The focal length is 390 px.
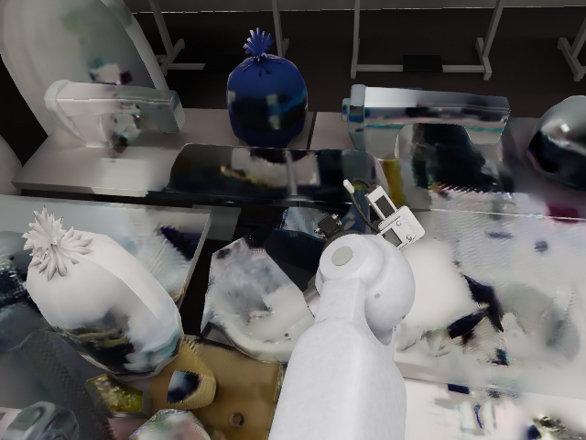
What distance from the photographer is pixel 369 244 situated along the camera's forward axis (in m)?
0.36

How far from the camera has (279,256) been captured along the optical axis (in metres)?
0.82

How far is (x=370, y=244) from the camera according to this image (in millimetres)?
361

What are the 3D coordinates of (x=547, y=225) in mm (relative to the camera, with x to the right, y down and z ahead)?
(772, 15, 1192)

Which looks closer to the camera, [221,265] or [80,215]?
[221,265]

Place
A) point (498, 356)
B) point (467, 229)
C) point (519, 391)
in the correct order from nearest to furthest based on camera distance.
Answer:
point (519, 391), point (498, 356), point (467, 229)

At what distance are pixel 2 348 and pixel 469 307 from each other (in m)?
1.25

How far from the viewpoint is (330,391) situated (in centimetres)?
27.8

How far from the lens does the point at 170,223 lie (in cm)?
141.7

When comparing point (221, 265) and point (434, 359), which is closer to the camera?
point (434, 359)

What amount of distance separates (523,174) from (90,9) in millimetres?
1978

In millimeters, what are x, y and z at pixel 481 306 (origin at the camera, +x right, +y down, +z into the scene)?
(494, 227, 1029)

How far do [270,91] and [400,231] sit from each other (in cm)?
99.6

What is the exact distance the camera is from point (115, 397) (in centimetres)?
88.5

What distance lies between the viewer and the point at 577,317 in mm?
998

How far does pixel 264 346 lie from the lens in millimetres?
1001

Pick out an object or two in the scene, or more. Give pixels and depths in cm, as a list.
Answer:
- white bag [124, 337]: 87.1 cm

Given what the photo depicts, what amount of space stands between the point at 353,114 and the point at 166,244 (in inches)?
30.38
